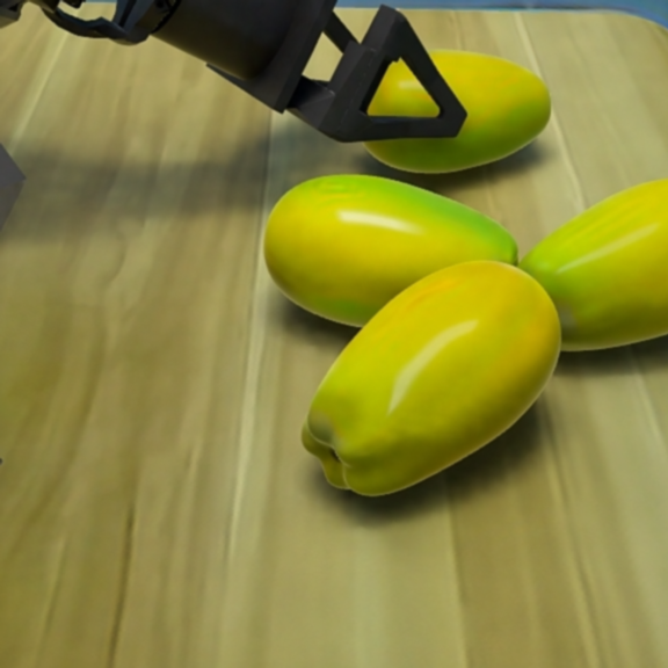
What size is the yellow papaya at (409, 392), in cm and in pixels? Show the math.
True size ~ 10.8 cm
Opposite edges: (317, 458), (547, 294)
Size in the image = sqrt((547 - 317)**2 + (458 - 294)**2) = 282 px
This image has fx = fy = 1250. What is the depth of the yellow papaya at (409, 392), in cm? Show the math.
Depth = focal length * true size / size in the image = 1250 * 10.8 / 282 = 47.9 cm
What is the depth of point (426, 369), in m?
0.45
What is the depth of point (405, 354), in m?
0.45
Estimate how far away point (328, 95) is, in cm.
59.2
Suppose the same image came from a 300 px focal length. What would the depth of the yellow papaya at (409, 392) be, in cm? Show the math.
Depth = focal length * true size / size in the image = 300 * 10.8 / 282 = 11.5 cm
